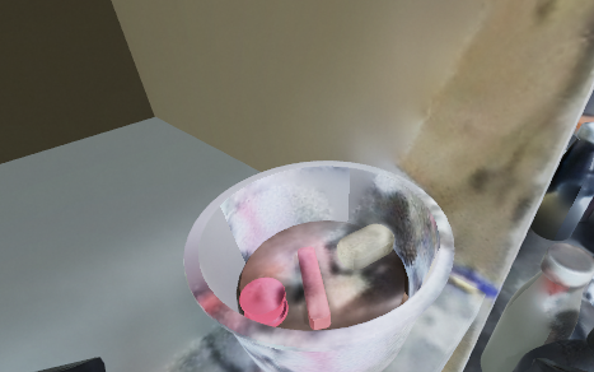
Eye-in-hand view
Query: how far is it the white round container at [221, 241] to the grey-green bottle at [557, 287]
Answer in a sentence.
Result: The actual distance between the white round container at [221, 241] and the grey-green bottle at [557, 287] is close to 9 inches.
Query: The off-white rounded block at [374, 238] is how far from the camera? Answer in a sentence.
Result: The estimated depth of the off-white rounded block at [374, 238] from the camera is 5 inches.
Query: How much distance lies between the spot at pixel [232, 214] and the spot at pixel [391, 349], point to point? Answer in a sentence.
Result: The distance separating the spot at pixel [232, 214] and the spot at pixel [391, 349] is roughly 3 inches.
